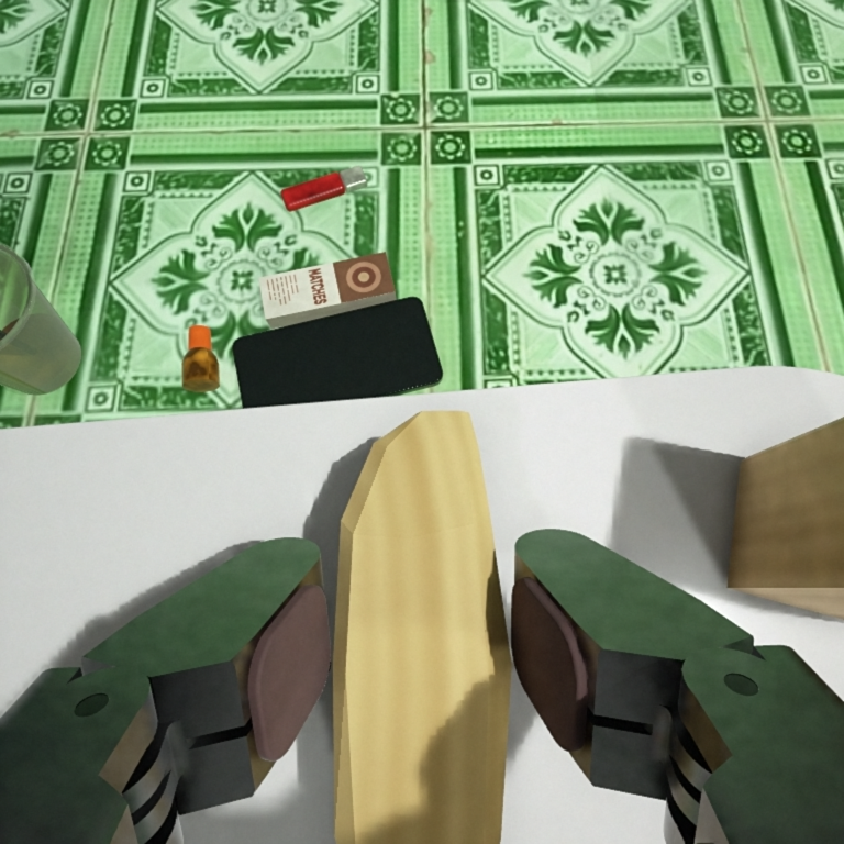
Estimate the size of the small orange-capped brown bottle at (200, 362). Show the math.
Physical span: about 4.7 cm
Endpoints: (200, 347), (200, 392)
Span in the image = 392 - 347 = 45 px
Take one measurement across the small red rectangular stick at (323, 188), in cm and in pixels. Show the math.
Physical span: about 10.1 cm
Endpoints: (283, 201), (364, 175)
Span in the image = sqrt((364 - 283)^2 + (201 - 175)^2) = 85 px
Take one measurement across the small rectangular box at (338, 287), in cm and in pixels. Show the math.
Physical span: about 14.4 cm
Endpoints: (262, 303), (392, 277)
Span in the image = sqrt((392 - 262)^2 + (303 - 277)^2) = 133 px
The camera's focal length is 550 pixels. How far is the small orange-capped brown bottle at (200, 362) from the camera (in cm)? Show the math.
Depth = focal length * physical span / span in the image = 550 * 4.7 / 45 = 57.4 cm
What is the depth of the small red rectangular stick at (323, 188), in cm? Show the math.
Depth = focal length * physical span / span in the image = 550 * 10.1 / 85 = 65.4 cm
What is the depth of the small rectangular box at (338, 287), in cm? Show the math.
Depth = focal length * physical span / span in the image = 550 * 14.4 / 133 = 59.5 cm
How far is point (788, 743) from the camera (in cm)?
7.9
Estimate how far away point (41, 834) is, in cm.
7.0
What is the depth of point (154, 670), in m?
0.099
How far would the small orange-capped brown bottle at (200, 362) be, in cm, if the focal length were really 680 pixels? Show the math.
Depth = focal length * physical span / span in the image = 680 * 4.7 / 45 = 71.0 cm
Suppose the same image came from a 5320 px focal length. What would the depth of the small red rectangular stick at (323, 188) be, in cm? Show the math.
Depth = focal length * physical span / span in the image = 5320 * 10.1 / 85 = 632.1 cm
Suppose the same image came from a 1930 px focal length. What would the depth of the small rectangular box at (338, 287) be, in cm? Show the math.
Depth = focal length * physical span / span in the image = 1930 * 14.4 / 133 = 209.0 cm
